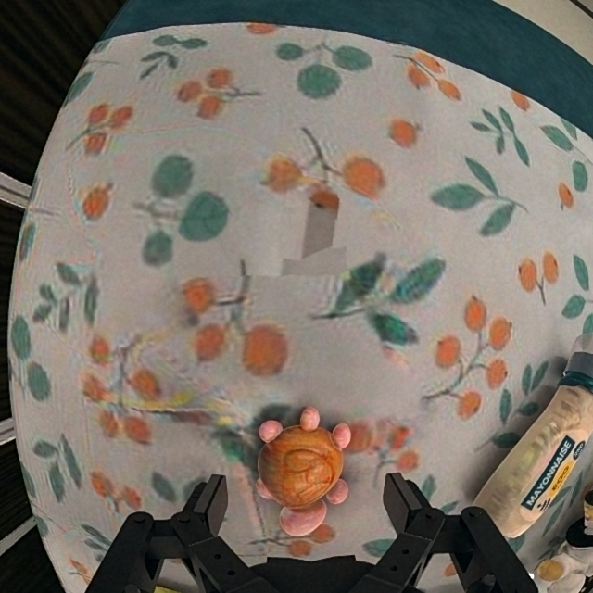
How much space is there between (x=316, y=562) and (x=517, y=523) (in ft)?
0.538

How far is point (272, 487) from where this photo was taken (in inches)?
5.63

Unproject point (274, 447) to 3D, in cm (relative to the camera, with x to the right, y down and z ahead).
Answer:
(-1.2, 8.2, 15.0)

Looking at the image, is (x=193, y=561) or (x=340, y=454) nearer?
(x=193, y=561)

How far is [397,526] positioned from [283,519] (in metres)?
0.070

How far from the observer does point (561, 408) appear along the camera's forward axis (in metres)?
0.139

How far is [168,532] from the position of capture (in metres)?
0.086

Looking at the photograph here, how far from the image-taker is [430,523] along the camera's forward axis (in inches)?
3.39

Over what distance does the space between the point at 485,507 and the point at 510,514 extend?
2.1 centimetres

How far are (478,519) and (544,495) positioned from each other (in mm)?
115

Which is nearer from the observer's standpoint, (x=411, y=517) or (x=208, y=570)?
(x=208, y=570)

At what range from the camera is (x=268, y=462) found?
0.148 metres

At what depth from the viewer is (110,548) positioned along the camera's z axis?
0.210ft

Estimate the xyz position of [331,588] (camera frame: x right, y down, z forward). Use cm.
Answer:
(1.1, 9.0, 6.0)

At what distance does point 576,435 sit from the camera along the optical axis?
4.89 inches

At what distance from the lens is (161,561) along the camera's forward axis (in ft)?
0.267

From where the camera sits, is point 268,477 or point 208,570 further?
point 268,477
